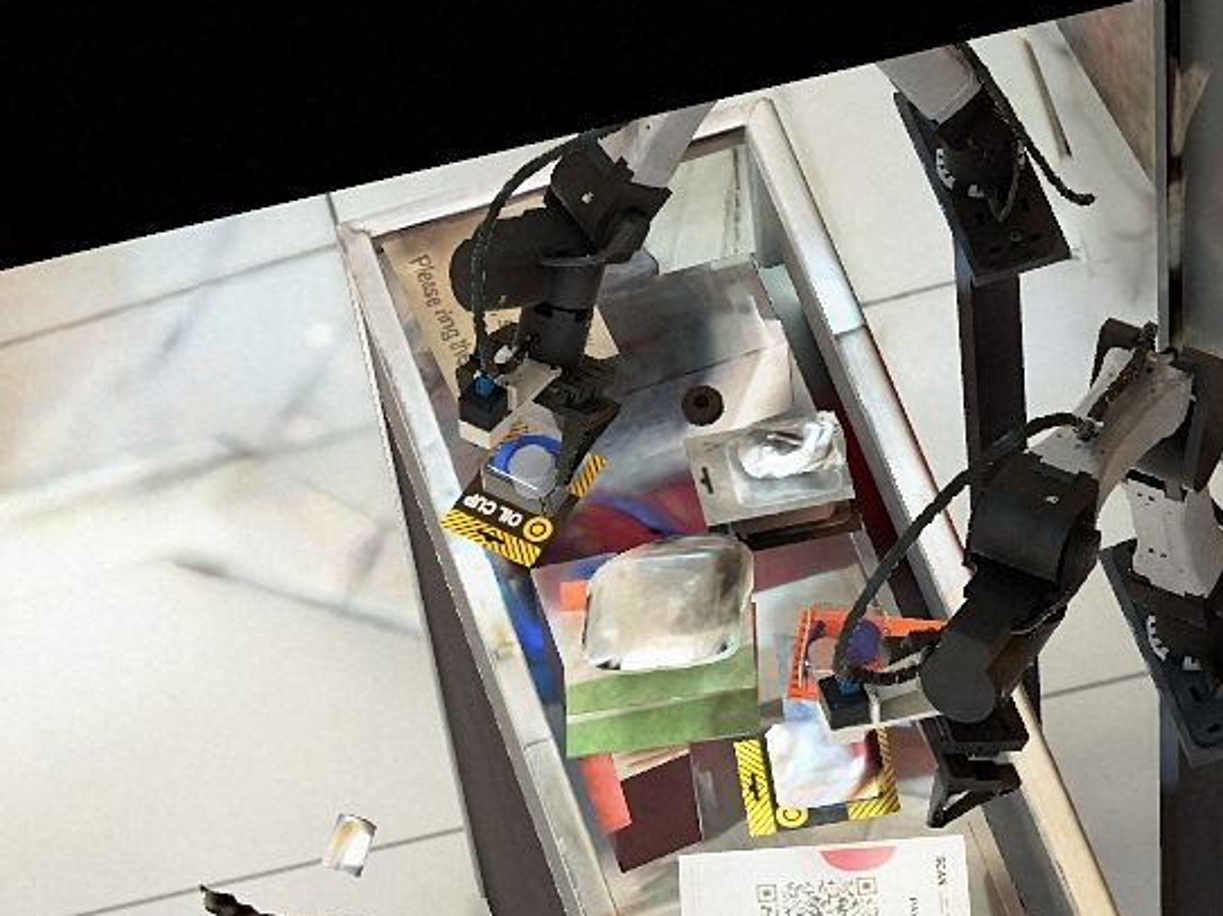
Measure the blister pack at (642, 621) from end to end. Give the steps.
Physical size ≈ 14.9 cm
Opposite edges: (564, 634), (750, 605)
Apparent size = √((750 - 564)² + (634 - 605)²) = 188 px
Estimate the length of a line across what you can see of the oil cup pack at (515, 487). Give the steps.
Physical size ≈ 7.9 cm
Opposite edges: (483, 465), (563, 521)
Apparent size = √((563 - 483)² + (521 - 465)²) = 98 px
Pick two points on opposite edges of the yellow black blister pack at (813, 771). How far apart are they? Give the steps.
Physical size ≈ 11.8 cm
Opposite edges: (742, 784), (890, 759)
Apparent size = √((890 - 742)² + (784 - 759)²) = 150 px
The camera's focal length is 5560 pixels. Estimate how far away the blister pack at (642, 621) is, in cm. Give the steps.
Distance from the camera = focal length × physical size / apparent size = 5560 × 14.9 / 188 = 440.7 cm
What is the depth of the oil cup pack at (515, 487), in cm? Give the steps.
Distance from the camera = focal length × physical size / apparent size = 5560 × 7.9 / 98 = 448.2 cm
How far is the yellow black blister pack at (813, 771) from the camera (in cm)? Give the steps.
Distance from the camera = focal length × physical size / apparent size = 5560 × 11.8 / 150 = 437.4 cm
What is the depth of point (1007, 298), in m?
4.777
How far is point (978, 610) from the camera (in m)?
3.791
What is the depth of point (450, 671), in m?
5.020
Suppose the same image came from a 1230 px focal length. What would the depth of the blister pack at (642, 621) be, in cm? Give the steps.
Distance from the camera = focal length × physical size / apparent size = 1230 × 14.9 / 188 = 97.5 cm
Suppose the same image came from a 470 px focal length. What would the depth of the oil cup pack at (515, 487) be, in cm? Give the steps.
Distance from the camera = focal length × physical size / apparent size = 470 × 7.9 / 98 = 37.9 cm
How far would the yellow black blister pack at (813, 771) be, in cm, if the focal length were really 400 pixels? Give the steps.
Distance from the camera = focal length × physical size / apparent size = 400 × 11.8 / 150 = 31.5 cm
